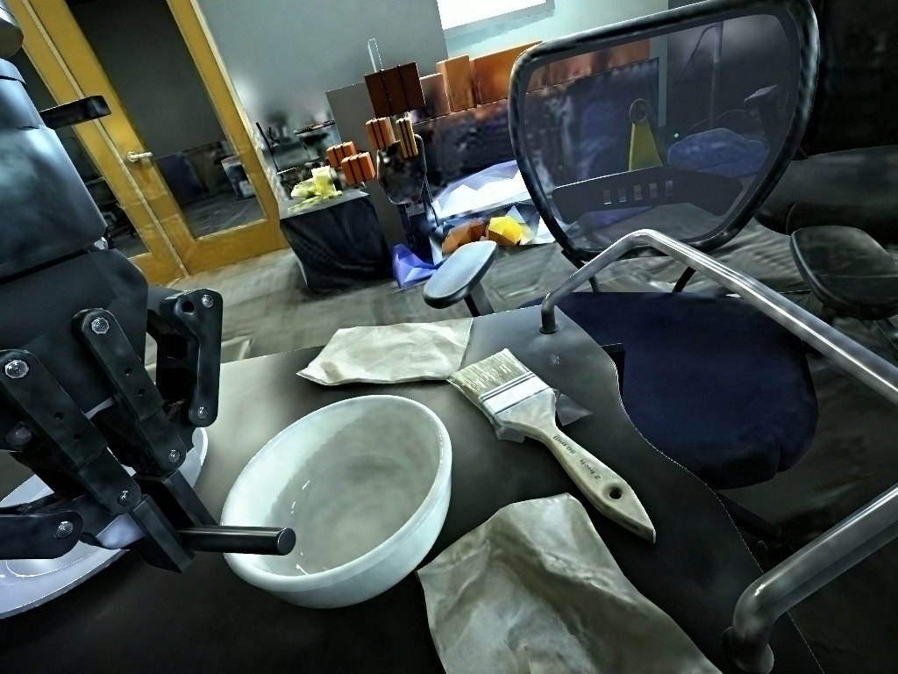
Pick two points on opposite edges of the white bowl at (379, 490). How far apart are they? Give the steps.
Actual size ~ 12.4 cm
Opposite edges: (258, 587), (433, 412)
Size in the image = sqrt((433 - 258)**2 + (587 - 412)**2) = 247 px
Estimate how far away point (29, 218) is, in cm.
11.7
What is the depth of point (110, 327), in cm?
15.2
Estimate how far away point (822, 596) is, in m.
0.807
